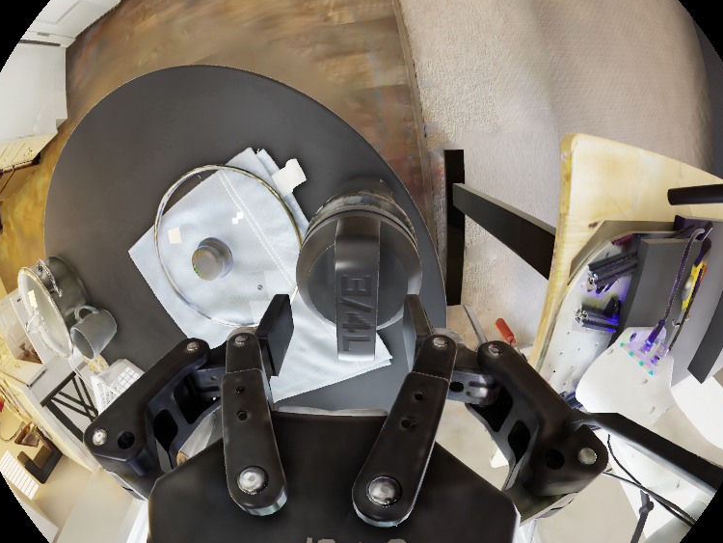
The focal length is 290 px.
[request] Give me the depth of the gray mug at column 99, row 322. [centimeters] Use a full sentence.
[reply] The camera is separated from the gray mug at column 99, row 322 by 44.3 cm.
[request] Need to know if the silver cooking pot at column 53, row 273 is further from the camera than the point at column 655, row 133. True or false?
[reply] false
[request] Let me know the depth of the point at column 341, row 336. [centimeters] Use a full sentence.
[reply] The estimated depth of the point at column 341, row 336 from the camera is 13.5 cm.
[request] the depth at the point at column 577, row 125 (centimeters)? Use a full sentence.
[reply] The point at column 577, row 125 is at a depth of 92.9 cm.
